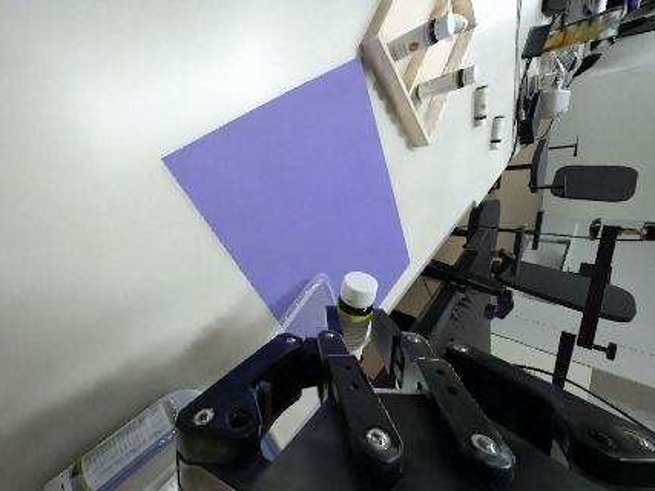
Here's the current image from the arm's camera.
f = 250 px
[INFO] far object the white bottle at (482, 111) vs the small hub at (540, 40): the small hub
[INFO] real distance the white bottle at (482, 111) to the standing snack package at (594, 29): 623 mm
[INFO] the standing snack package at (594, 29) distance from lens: 820 mm
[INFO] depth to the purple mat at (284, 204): 252 mm
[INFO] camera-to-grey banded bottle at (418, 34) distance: 293 mm
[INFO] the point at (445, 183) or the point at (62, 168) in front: the point at (62, 168)
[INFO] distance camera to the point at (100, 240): 150 mm
